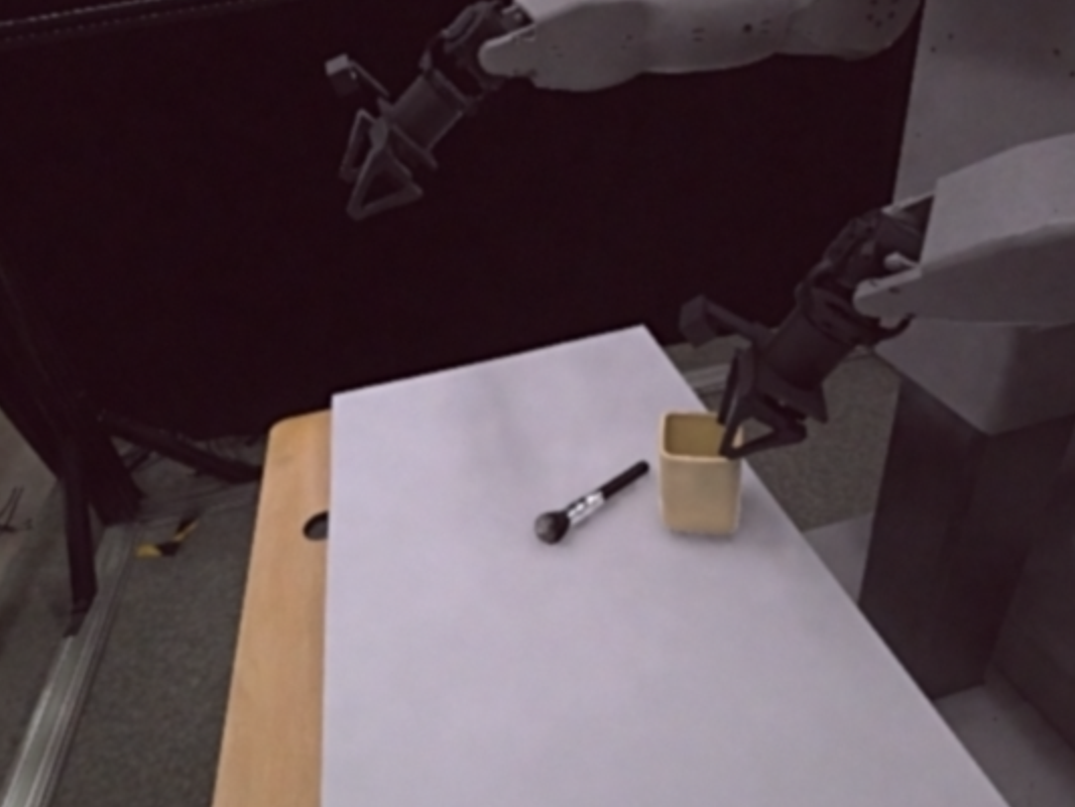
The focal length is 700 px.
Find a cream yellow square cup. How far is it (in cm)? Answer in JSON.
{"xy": [682, 442], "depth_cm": 77.8}
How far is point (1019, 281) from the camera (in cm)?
45.2
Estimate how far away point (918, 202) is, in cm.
53.4
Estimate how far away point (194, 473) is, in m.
1.938
